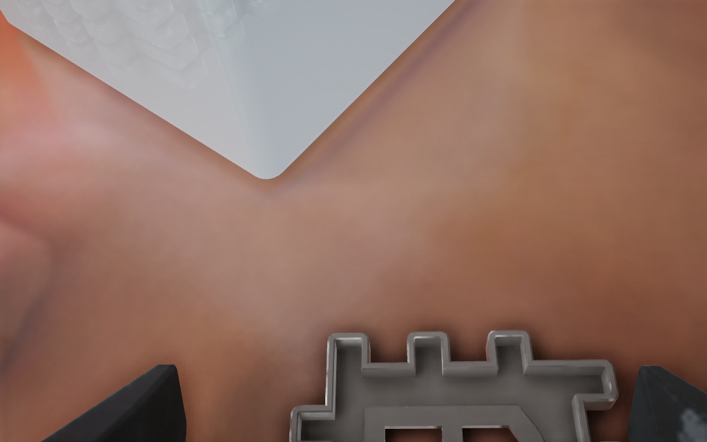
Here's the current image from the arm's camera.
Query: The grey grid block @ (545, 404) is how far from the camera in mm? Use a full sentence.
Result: Relative to the camera, the grey grid block @ (545, 404) sits at a depth of 124 mm.
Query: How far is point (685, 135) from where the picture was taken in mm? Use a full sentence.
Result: Relative to the camera, point (685, 135) sits at a depth of 157 mm.
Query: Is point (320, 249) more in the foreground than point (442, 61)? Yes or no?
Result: Yes
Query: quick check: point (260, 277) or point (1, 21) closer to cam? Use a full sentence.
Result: Between point (260, 277) and point (1, 21), the one closer to the camera is point (260, 277).
